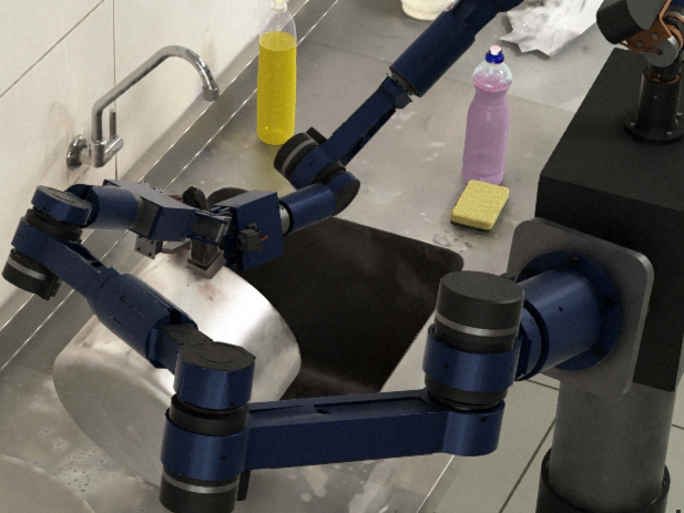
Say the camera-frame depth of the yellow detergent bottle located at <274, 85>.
3.63 metres.

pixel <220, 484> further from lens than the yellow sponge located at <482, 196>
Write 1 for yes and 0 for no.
0

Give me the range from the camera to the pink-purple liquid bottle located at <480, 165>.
3.60 metres.

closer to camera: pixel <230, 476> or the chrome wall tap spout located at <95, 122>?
Pixel <230, 476>.

